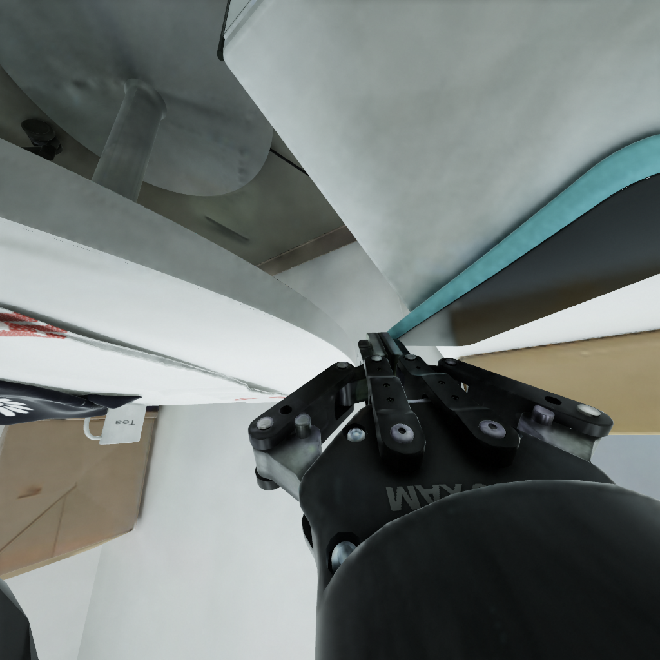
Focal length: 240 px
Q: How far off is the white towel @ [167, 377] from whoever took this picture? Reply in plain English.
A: Depth: 27.7 cm.
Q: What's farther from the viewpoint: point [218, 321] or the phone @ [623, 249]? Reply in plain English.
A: Point [218, 321] is further away.
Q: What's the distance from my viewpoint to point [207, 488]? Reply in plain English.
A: Roughly 109.0 cm.
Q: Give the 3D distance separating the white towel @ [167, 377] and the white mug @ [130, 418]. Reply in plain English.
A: Somewhere around 51.9 cm.
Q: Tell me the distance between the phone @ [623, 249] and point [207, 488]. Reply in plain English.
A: It comes to 141.0 cm.
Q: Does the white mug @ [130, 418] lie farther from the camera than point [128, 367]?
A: yes
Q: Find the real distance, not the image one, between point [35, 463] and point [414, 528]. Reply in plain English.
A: They're about 170.9 cm apart.
